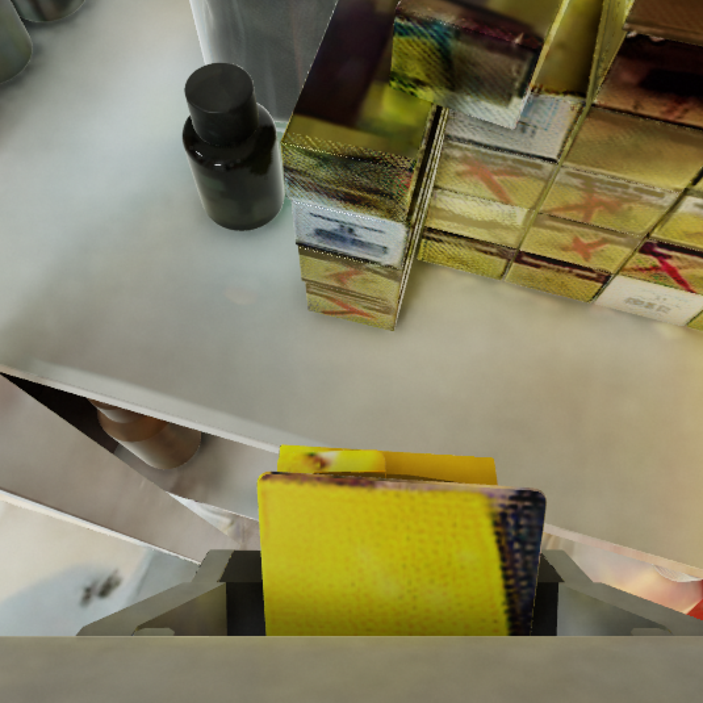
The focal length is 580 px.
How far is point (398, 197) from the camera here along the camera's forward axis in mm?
207

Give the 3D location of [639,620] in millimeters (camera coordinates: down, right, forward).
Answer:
(41, 43, 87)

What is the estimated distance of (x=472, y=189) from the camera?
26.0cm

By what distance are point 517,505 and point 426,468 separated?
0.099 feet

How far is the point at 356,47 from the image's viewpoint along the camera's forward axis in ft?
0.712

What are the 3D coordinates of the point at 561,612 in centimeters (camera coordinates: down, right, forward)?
(4.5, 3.6, 9.9)

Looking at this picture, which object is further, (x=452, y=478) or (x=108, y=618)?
(x=452, y=478)

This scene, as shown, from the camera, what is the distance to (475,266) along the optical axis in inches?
12.15

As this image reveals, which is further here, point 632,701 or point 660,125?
point 660,125

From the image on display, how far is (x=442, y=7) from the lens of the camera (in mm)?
183

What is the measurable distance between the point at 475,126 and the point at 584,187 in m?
0.052

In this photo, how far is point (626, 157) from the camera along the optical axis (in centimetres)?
22.2

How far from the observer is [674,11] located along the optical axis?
0.565ft

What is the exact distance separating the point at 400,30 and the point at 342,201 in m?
0.058

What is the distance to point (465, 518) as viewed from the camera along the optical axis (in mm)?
82

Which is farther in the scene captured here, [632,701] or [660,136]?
[660,136]

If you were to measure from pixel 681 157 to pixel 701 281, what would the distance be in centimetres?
7.9

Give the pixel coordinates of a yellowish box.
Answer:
(523,188)
